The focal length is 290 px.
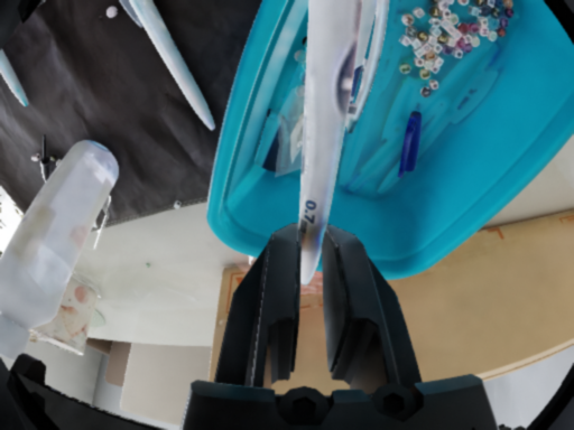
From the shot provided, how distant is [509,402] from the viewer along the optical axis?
0.516 metres

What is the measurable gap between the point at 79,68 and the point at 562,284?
0.455m

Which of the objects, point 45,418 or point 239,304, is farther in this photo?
point 239,304

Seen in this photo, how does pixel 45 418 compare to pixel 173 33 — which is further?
pixel 173 33

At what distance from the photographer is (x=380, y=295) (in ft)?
0.221

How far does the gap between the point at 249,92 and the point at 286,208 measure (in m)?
0.104

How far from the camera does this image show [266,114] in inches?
6.47

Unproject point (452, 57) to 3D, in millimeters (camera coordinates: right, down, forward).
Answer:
(96, -91, 128)

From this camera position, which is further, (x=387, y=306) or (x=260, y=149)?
(x=260, y=149)

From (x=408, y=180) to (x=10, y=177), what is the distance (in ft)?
1.249

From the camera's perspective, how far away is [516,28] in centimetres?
10.3

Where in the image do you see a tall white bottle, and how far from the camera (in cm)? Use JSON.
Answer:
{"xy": [57, 240], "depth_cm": 13.0}

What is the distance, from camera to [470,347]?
0.192 m

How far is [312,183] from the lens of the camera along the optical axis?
0.078 m

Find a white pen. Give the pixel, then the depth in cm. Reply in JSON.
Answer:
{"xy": [322, 102], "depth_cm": 6.0}

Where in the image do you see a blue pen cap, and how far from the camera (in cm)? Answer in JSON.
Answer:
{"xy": [408, 158], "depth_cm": 17.5}

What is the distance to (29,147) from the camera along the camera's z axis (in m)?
0.181

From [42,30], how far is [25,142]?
116 millimetres

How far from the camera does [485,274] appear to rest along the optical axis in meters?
0.228

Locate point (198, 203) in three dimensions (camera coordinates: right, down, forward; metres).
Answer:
(-0.074, -0.010, 0.233)
